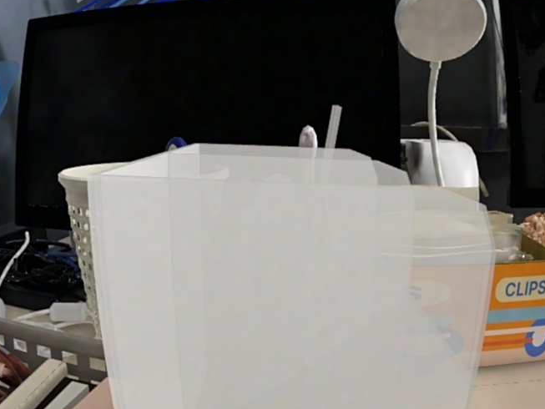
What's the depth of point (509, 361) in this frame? 12.5 inches
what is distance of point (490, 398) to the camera 11.0 inches
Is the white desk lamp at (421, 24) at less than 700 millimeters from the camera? Yes
